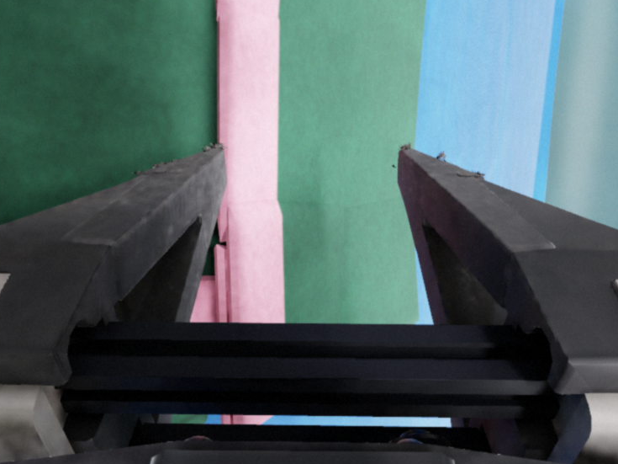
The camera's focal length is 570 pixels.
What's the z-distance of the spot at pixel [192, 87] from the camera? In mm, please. approx. 167 millimetres
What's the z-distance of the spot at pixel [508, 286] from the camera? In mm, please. approx. 88 millimetres
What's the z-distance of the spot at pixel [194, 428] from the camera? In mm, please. approx. 107 millimetres
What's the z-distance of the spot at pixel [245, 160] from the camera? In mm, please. approx. 181 millimetres
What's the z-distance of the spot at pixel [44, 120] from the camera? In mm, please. approx. 131 millimetres
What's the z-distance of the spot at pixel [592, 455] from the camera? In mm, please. approx. 76 millimetres
